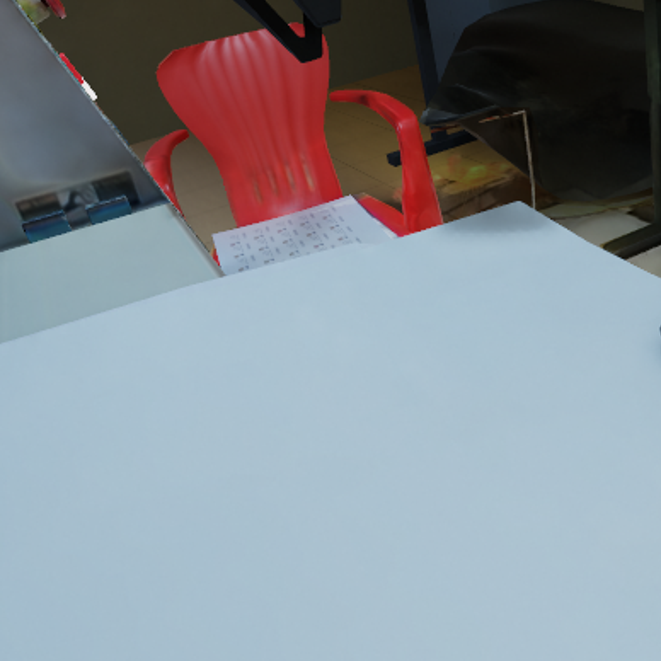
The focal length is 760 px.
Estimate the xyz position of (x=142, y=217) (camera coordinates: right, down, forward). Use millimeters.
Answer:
(-135, -83, 576)

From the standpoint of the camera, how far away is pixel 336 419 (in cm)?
27.7

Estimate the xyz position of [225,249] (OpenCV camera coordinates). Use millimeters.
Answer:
(-224, -179, 1714)

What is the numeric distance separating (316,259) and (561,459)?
23.5 centimetres

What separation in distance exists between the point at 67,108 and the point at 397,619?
47.2 centimetres

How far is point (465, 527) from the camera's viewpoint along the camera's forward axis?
0.694 ft

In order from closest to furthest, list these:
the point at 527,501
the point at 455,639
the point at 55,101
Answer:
the point at 455,639 < the point at 527,501 < the point at 55,101

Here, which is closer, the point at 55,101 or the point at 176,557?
the point at 176,557

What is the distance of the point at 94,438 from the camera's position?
0.303 meters

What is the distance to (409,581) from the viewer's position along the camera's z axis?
0.200 metres

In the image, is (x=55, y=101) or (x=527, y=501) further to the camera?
(x=55, y=101)

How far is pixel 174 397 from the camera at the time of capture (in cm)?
31.8

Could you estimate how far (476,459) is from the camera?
0.236 m

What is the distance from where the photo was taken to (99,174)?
57.7 centimetres

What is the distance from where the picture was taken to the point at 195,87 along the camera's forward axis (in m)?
1.851

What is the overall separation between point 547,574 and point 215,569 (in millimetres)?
95

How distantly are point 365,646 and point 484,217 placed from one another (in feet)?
0.942

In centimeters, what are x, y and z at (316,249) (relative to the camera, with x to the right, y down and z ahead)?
(-2.5, -16.8, 159.1)

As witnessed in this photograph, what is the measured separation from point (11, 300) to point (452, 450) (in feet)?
1.086

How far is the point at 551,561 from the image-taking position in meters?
0.193

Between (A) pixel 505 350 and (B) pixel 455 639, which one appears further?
(A) pixel 505 350

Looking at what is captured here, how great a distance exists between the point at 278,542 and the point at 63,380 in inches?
6.54

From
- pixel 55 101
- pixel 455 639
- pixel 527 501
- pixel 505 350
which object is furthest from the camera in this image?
pixel 55 101
